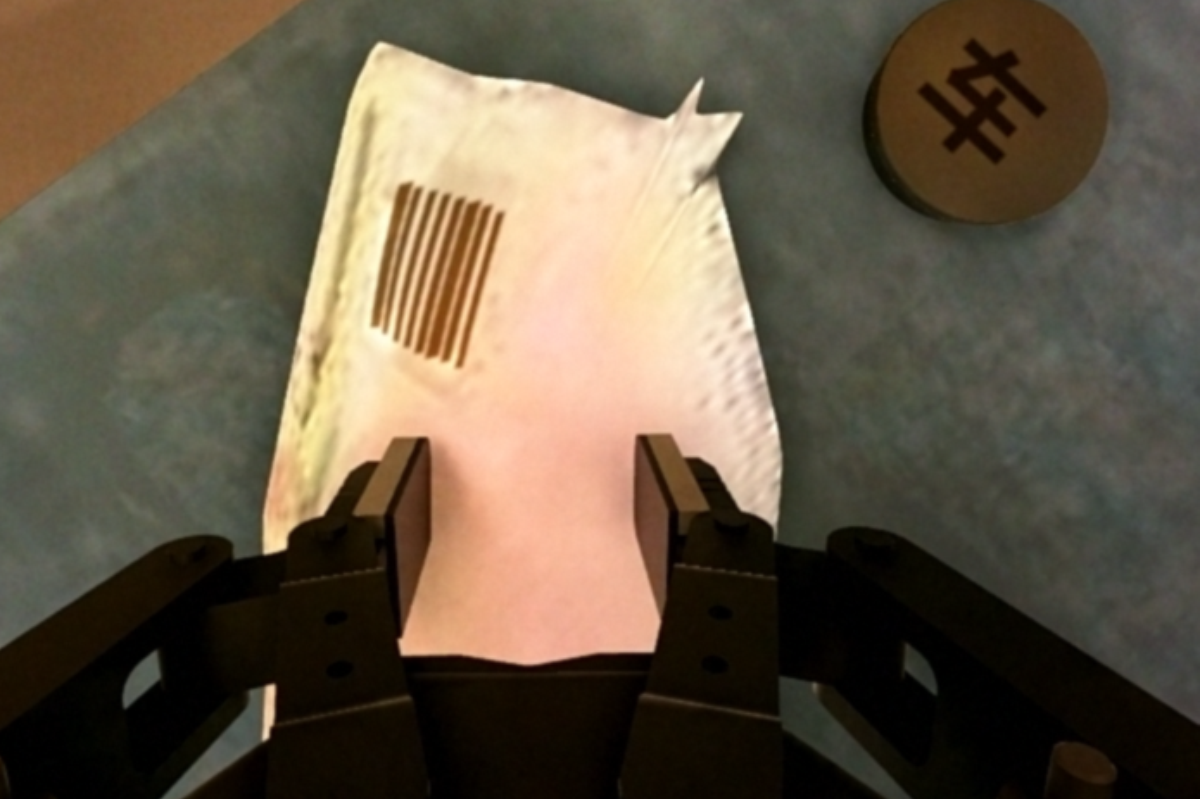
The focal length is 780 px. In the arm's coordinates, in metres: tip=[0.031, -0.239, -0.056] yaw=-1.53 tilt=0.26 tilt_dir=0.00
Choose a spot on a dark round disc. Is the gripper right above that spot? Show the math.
Dark round disc: at (1009, 116)
Going straight down, the gripper lands at: (532, 486)
Gap right in the picture ≈ 0.107 m
Gap up in the picture ≈ 0.079 m
Picture right, in the arm's axes = (cos(yaw), sin(yaw)) = (cos(-1.53), sin(-1.53)) = (0.041, -0.999)
Picture up, in the arm's axes = (-sin(yaw), cos(yaw)) = (0.999, 0.041)
Move = gap right × picture right + gap up × picture up = 0.107 × (0.041, -0.999) + 0.079 × (0.999, 0.041) = (0.083, -0.104) m
Goal = tip + move = (0.031, -0.239) + (0.083, -0.104) = (0.114, -0.343) m
Distance to move = √(0.083² + (-0.104)²) = 0.133 m
Lined up (within 0.02 m)? 0.133 ≥ 0.02, so no
